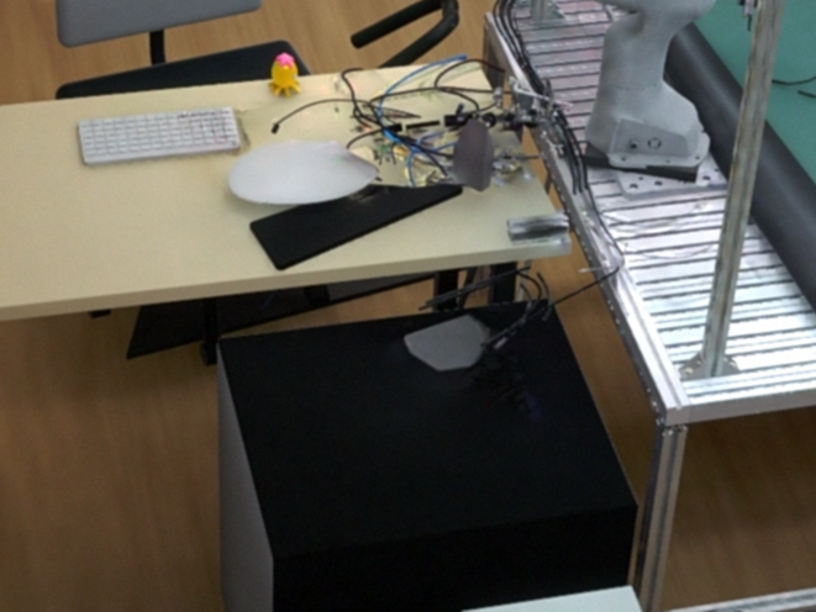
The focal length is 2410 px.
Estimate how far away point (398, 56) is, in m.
4.853
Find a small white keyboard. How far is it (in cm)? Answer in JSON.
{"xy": [117, 131], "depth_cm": 433.1}
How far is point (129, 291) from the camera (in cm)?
401.6
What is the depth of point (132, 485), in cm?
467.3
